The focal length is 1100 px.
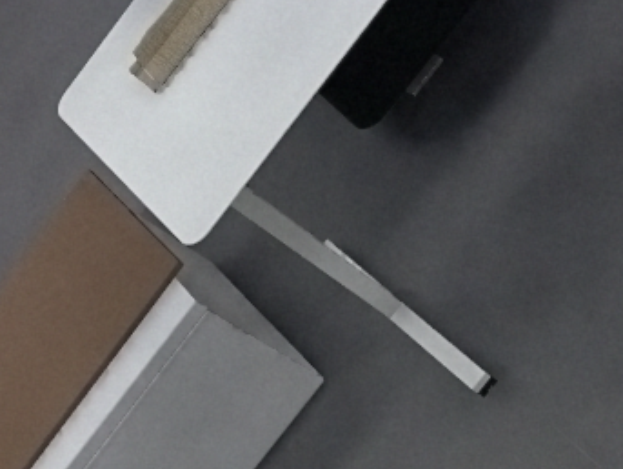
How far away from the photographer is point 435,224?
2.43 metres

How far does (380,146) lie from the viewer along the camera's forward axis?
265.6 cm

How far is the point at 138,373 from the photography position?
6.975 feet

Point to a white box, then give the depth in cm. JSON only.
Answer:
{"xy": [227, 359], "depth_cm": 223.1}

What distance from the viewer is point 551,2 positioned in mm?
2526

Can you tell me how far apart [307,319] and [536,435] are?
2.278ft

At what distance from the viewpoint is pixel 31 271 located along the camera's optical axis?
2499 millimetres

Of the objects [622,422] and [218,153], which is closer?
[218,153]

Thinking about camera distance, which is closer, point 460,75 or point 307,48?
point 307,48

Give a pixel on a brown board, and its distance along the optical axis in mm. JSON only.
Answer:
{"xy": [29, 320], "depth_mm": 2414}

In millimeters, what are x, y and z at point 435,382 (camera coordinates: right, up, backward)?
(253, -303, -2229)

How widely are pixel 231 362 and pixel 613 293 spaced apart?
2.527ft

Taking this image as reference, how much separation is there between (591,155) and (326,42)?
0.84 m

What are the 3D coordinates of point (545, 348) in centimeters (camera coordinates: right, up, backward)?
(45.3, -21.9, -210.3)

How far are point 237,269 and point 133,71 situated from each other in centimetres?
98.4

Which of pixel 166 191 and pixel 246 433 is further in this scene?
pixel 246 433

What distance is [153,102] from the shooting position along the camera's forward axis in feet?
6.08

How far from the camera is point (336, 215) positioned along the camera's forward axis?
263.9cm

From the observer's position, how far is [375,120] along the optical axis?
248.3cm
